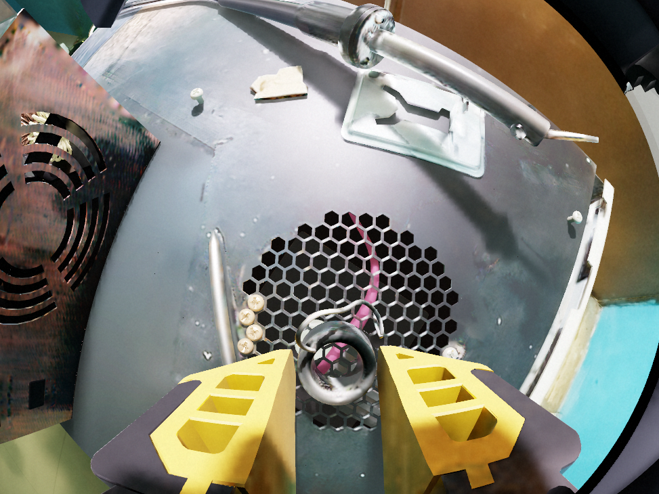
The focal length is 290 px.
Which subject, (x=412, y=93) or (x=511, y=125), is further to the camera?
(x=412, y=93)

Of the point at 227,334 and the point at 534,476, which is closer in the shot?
the point at 534,476

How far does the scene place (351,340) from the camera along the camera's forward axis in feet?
0.266

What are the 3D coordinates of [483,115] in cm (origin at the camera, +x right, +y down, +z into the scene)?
(7.0, -6.0, 11.0)

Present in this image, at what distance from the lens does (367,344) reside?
3.22 inches

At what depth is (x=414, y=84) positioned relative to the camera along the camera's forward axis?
10.9 centimetres

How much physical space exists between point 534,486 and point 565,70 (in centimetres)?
35.7

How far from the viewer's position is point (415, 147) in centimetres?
10.5

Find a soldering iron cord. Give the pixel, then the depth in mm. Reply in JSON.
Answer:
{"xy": [144, 1], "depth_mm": 120}

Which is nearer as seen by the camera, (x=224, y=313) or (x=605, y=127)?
(x=224, y=313)

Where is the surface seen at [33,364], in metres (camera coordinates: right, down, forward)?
(-0.117, 0.046, 0.065)

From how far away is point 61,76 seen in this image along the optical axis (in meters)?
0.048

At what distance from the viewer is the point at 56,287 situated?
7.5 centimetres

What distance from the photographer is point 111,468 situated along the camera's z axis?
1.01 inches

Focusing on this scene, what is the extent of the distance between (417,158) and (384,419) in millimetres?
93

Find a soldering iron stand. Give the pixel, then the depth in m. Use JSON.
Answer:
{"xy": [452, 151], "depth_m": 0.104}

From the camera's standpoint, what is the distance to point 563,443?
0.027 meters

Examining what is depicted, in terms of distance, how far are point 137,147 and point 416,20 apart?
33.6cm

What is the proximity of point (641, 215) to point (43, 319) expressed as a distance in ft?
1.953

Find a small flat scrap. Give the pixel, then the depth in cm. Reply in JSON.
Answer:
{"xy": [286, 84], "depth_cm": 10.9}
